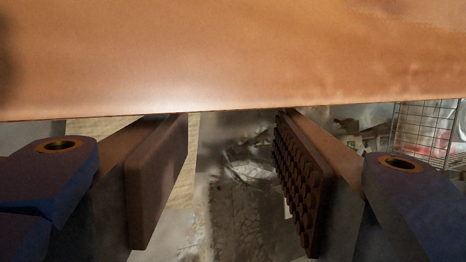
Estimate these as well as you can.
1. Would moving the gripper 36 cm in its pointing direction leave it still before the wire basket located at (449,147)?
no
2. Relative to my fingertips, how far to the side is the wire basket located at (449,147) (centimeters)? Use signs: + is right.
29.2
